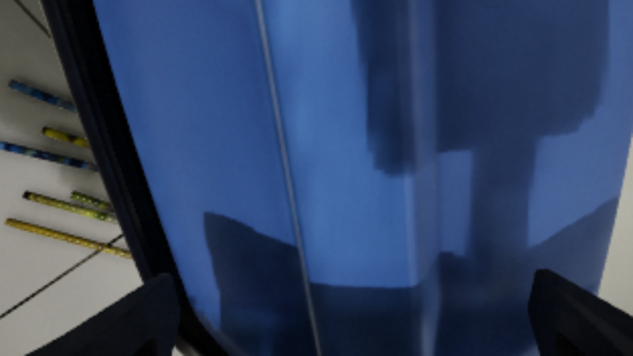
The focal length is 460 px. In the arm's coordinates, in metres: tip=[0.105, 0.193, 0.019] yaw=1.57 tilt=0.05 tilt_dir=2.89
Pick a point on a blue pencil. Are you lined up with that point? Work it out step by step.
Blue pencil: pixel (13, 83)
Spot straight below the gripper: (346, 154)
Error right in the picture ≈ -0.272 m
Error up in the picture ≈ -0.018 m, after correcting for the viewing angle (in raw pixels, the point is above the landing spot)
Picture right, in the arm's axes = (cos(yaw), sin(yaw)) = (cos(1.57), sin(1.57)) = (0.001, 1.000)
Picture up, in the arm's axes = (-sin(yaw), cos(yaw)) = (-1.000, 0.001)
Move = error right * picture right + error up * picture up = -0.272 * (0.001, 1.000) + (-0.018) * (-1.000, 0.001) = (0.018, -0.272) m
New position = tip + move = (0.105, 0.193) + (0.018, -0.272) = (0.123, -0.079) m
Length of the move = sqrt(0.018^2 + (-0.272)^2) = 0.273 m
Lined up (within 0.02 m)? 0.273 >= 0.02, so no
